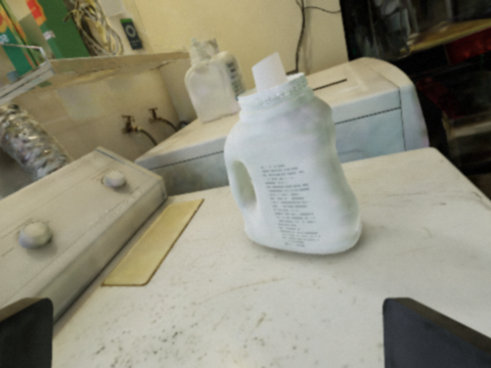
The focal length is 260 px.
Question: The white detergent bottle near (291, 138): still ahead of the fingertips after they advance 71 mm in the direction they face?
(A) Yes (B) No
Answer: (A) Yes

Question: Work out how far left or right the white detergent bottle near (291, 138) is from the claw.
(A) left: 64 mm (B) right: 64 mm
Answer: (B) right: 64 mm

Question: tool tip to the spot at pixel (181, 227), distance please
(A) 198 mm (B) 391 mm
Answer: (B) 391 mm

Question: Give the lateral move that would center the gripper on the yellowish rectangular panel near (140, 256).
(A) right: 133 mm (B) left: 133 mm
Answer: (B) left: 133 mm

Question: In the tool frame, what's the up-or-down component of the offset to the white detergent bottle near (291, 138) from the tool axis?
(A) up: 93 mm (B) down: 93 mm
Answer: (A) up: 93 mm

